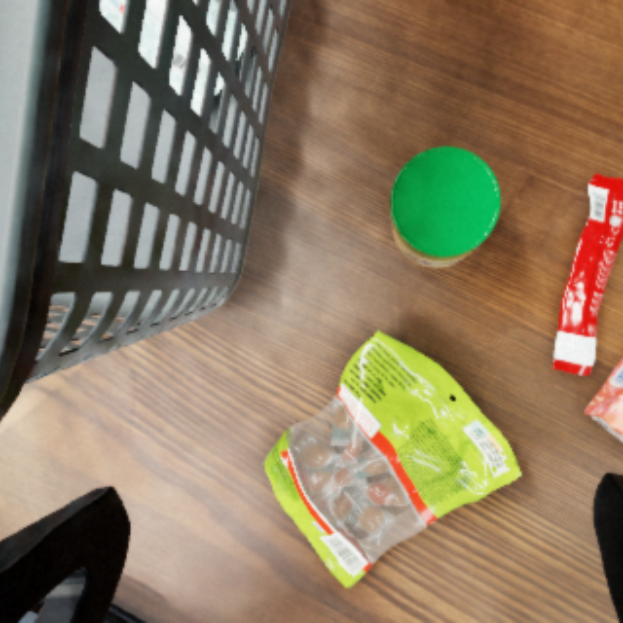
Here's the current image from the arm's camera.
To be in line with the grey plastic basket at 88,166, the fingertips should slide 0.080 m left.
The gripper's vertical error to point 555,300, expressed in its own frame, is 0.057 m down.
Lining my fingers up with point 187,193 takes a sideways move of 0.078 m left.
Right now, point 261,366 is 0.293 m from the gripper tips.
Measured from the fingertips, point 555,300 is 0.305 m away.
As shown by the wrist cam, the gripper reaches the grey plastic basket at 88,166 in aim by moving up.
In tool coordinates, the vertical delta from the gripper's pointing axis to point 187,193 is 0.041 m up.
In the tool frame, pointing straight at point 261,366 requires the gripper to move down.
